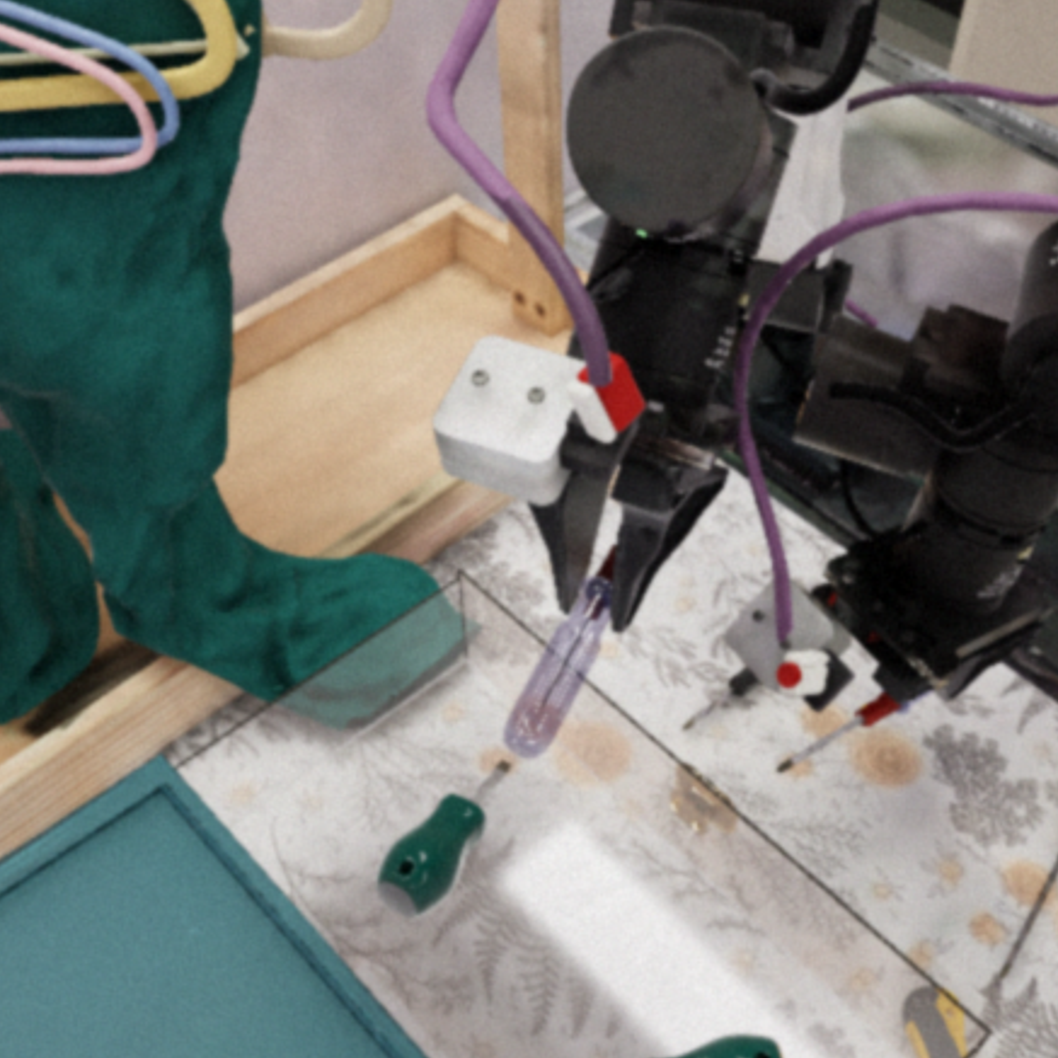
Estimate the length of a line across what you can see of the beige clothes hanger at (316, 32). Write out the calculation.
Actual size ≈ 5.5 cm
Edge pixels: (261, 43), (389, 19)
Size in pixels = sqrt((389 - 261)^2 + (43 - 19)^2) = 130 px
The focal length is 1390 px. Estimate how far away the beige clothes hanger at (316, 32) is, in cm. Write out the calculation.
Depth = focal length * actual size / size in pixels = 1390 * 5.5 / 130 = 58.8 cm
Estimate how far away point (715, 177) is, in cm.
40.8
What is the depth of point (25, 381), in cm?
66.7
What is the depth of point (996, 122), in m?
1.27
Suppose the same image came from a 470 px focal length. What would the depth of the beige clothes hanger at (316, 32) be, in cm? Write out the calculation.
Depth = focal length * actual size / size in pixels = 470 * 5.5 / 130 = 19.9 cm
